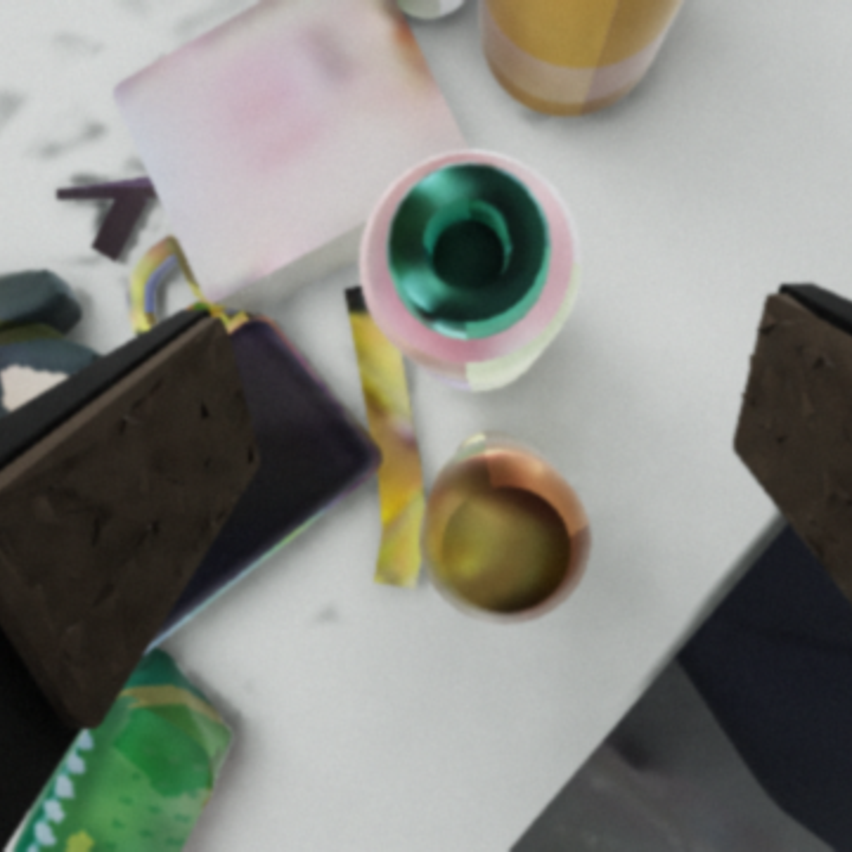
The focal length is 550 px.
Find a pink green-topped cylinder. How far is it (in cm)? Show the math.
Location: (469, 228)
Edge pixels: (398, 350), (542, 177)
Apparent size = √((542 - 398)² + (350 - 177)²) = 225 px
Physical size ≈ 4.6 cm
Distance = focal length · physical size / apparent size = 550 · 4.6 / 225 = 11.2 cm
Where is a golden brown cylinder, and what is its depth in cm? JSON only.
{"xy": [521, 536], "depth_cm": 10.7}
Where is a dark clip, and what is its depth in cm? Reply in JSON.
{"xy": [136, 188], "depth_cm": 21.5}
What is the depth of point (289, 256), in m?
0.188
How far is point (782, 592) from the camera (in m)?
0.616
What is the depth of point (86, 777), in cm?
20.3
